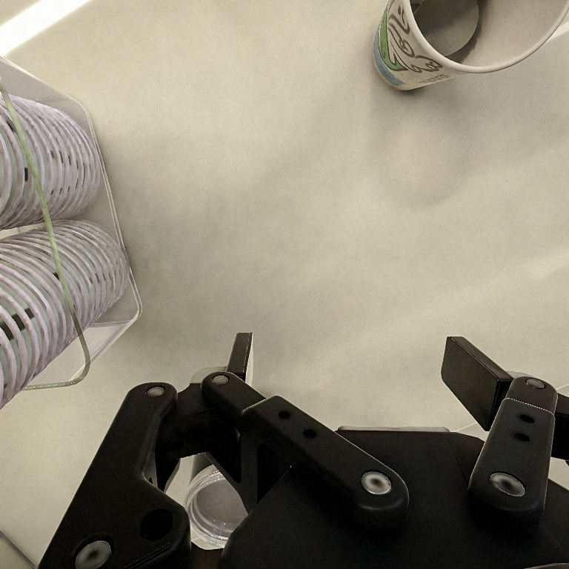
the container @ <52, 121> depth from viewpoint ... 23.0 centimetres.
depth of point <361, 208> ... 31.8 centimetres.
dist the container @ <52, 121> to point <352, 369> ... 32.7 centimetres.
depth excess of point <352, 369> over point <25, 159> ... 15.7 centimetres.
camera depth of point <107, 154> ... 29.8 centimetres.
